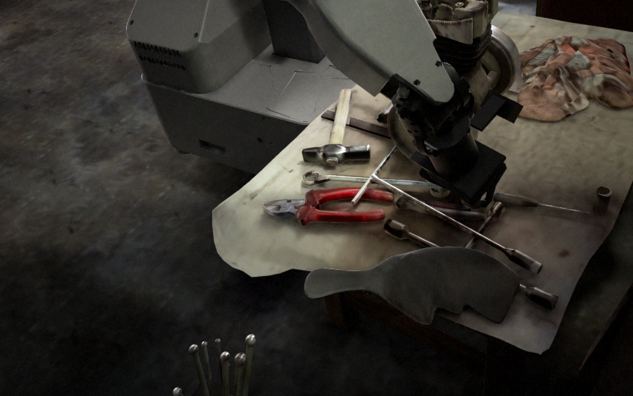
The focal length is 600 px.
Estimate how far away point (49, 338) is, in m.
1.187
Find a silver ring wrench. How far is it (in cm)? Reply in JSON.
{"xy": [321, 179], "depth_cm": 90.2}
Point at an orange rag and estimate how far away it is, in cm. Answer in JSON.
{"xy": [580, 60], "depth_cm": 96.4}
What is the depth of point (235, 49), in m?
1.266
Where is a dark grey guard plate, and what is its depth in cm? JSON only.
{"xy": [488, 281], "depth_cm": 71.1}
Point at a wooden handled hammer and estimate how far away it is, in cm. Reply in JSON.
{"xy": [318, 156], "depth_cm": 92.9}
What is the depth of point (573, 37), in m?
1.009
